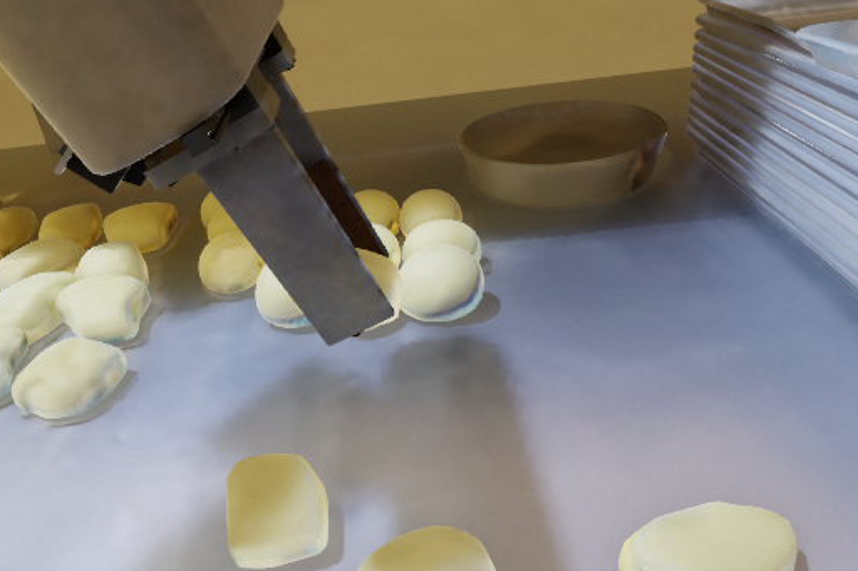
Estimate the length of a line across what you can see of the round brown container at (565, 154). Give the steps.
Real size: about 13.4 cm
Edges: (462, 154), (658, 154)
Size in pixels = 658 - 462 = 196 px
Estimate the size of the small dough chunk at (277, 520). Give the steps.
Real size: about 4.2 cm
Edges: (277, 454), (277, 565)
Size in pixels = 565 - 454 = 111 px
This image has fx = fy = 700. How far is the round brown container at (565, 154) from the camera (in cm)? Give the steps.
Distance from the camera = focal length * real size / size in pixels = 700 * 13.4 / 196 = 47.9 cm
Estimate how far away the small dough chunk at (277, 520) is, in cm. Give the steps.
Distance from the camera = focal length * real size / size in pixels = 700 * 4.2 / 111 = 26.5 cm
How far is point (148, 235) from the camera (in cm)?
48.5
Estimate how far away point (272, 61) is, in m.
0.237
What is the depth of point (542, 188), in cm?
47.3
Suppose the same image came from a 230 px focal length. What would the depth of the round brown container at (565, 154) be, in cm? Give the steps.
Distance from the camera = focal length * real size / size in pixels = 230 * 13.4 / 196 = 15.7 cm
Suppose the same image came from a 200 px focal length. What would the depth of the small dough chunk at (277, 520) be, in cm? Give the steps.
Distance from the camera = focal length * real size / size in pixels = 200 * 4.2 / 111 = 7.6 cm
